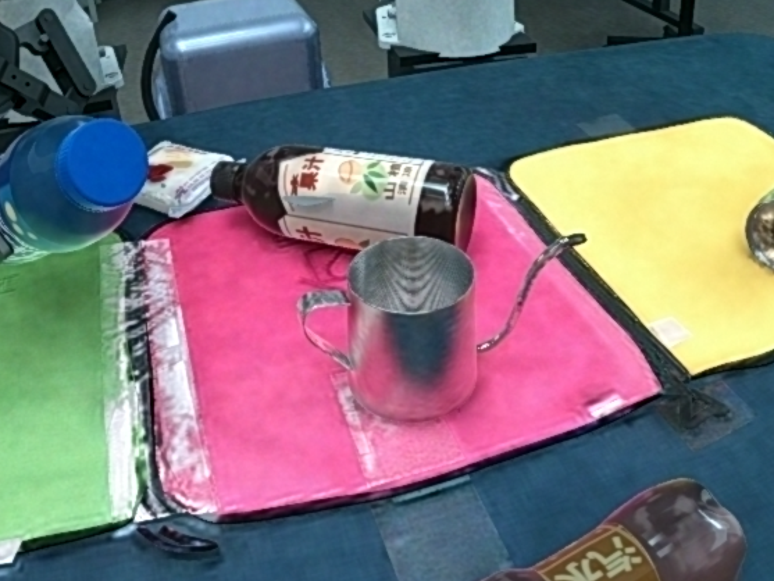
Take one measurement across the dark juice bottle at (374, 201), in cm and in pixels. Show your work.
Real size ≈ 17.3 cm
Edge pixels: (233, 185), (475, 214)
Apparent size = √((475 - 233)² + (214 - 185)²) = 244 px
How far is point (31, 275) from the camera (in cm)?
52.1
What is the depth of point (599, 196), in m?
0.56
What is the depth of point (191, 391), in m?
0.41
